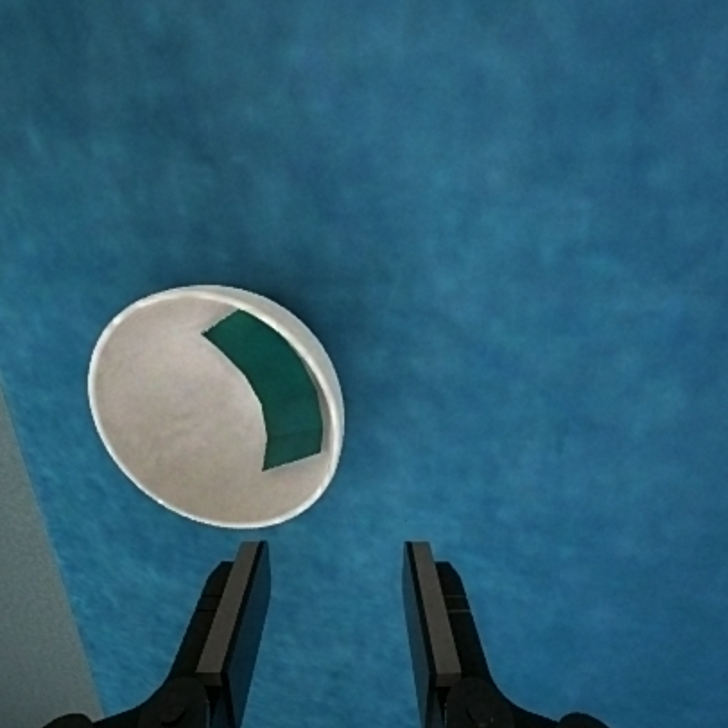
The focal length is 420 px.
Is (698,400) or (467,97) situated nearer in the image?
(467,97)

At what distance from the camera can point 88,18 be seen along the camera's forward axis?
180mm

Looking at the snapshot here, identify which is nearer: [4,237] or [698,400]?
[698,400]

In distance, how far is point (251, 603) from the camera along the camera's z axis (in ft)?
0.347

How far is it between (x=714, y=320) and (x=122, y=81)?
0.297 metres

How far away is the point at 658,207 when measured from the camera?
178 mm

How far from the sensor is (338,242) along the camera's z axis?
204mm

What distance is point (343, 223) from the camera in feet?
0.655

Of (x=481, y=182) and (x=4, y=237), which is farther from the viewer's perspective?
(x=4, y=237)

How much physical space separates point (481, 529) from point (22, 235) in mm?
317

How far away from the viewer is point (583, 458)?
230 mm

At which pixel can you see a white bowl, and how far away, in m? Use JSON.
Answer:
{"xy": [185, 386], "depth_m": 0.229}

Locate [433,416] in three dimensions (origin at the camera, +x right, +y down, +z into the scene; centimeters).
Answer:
(3.8, 2.8, 23.4)

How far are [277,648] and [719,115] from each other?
1.362ft

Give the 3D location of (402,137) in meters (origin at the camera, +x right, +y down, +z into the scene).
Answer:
(0.017, -0.102, 0.181)

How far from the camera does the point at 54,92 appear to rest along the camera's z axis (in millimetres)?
195

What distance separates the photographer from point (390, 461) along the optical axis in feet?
0.820

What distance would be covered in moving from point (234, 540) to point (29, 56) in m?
0.300
